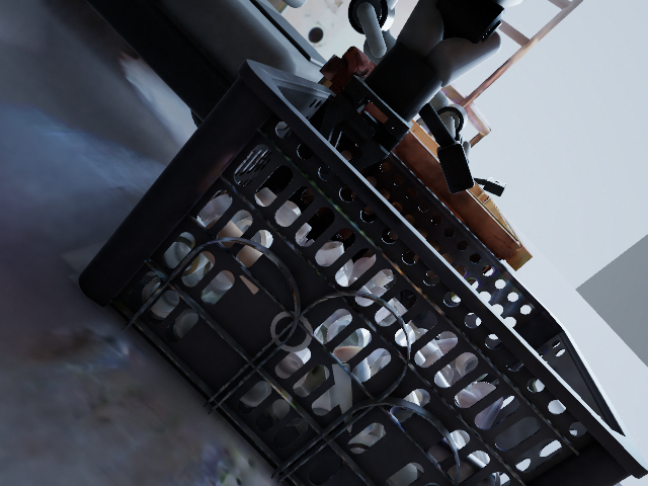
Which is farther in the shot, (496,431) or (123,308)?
(123,308)

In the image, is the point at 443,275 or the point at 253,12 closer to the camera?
the point at 443,275

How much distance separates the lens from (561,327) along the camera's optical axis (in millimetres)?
539

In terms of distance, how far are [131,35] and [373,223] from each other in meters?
0.544

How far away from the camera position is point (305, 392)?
16.32 inches

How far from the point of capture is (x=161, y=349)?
395 millimetres

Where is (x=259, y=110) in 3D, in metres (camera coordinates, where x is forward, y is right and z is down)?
(0.331, -0.042, -0.087)

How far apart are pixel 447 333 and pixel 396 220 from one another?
28.3 centimetres

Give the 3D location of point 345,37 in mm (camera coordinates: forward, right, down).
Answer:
(1575, 68, -643)

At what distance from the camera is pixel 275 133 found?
13.43 inches

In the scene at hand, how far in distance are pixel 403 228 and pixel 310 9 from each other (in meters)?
1.336

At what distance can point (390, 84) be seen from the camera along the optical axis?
0.431 meters

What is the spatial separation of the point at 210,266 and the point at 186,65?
1.278 feet

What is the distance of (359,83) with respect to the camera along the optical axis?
414 mm

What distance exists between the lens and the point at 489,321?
325 millimetres

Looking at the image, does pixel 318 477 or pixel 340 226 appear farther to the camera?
pixel 318 477

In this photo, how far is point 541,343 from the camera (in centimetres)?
54.6
